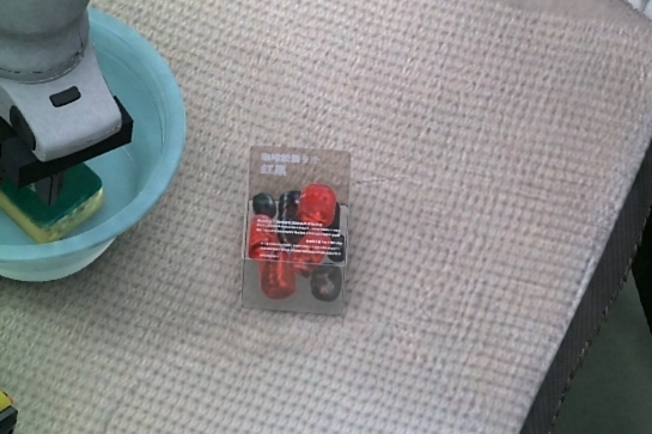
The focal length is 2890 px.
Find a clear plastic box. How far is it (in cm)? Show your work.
Pixel: (311, 255)
Endpoints: (290, 310), (301, 148)
Apparent span = √((301 − 290)² + (310 − 148)²) = 162 px
True span ≈ 13.0 cm
Distance from the camera = focal length × true span ÷ apparent span = 2890 × 13.0 ÷ 162 = 231.9 cm
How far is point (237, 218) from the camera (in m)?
2.372
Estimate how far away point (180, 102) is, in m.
2.319
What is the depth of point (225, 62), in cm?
246.2
